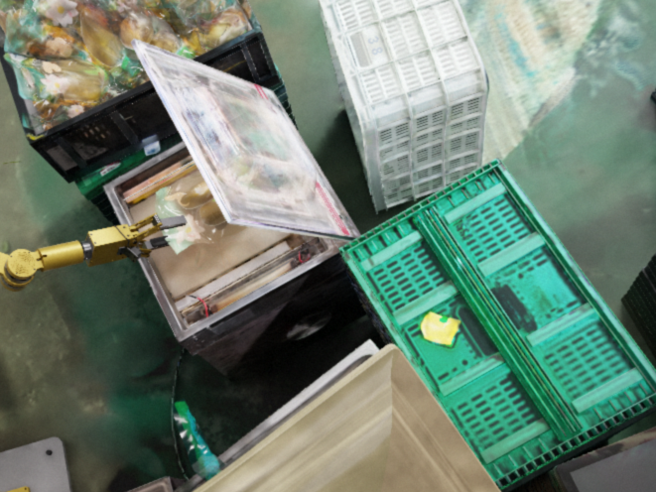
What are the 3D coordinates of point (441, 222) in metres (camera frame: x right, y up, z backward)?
(0.240, 0.049, -1.798)

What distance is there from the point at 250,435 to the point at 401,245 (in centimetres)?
53.6

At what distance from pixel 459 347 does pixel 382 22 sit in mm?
881

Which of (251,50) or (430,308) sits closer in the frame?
(430,308)

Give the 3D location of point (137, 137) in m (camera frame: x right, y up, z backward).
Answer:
(-0.475, 0.270, -2.035)

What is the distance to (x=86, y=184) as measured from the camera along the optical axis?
2.073m

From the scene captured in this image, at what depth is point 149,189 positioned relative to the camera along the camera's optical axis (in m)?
2.005

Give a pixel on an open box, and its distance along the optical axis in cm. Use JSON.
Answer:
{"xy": [250, 191], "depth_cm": 159.4}

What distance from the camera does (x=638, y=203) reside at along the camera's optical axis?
247.8 centimetres

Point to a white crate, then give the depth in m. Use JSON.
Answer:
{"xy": [399, 34], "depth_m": 2.098}

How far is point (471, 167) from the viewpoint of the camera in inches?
96.45

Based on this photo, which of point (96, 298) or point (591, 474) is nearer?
point (591, 474)

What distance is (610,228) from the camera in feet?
8.082

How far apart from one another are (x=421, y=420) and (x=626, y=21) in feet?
6.209

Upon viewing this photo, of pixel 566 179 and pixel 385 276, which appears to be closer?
pixel 385 276

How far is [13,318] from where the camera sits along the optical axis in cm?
261.4

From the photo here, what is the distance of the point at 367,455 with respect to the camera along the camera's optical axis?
1.190 meters

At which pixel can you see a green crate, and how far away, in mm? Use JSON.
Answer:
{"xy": [480, 268], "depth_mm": 1755}

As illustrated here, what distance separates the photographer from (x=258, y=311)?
1924 mm

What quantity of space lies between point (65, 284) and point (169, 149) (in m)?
0.856
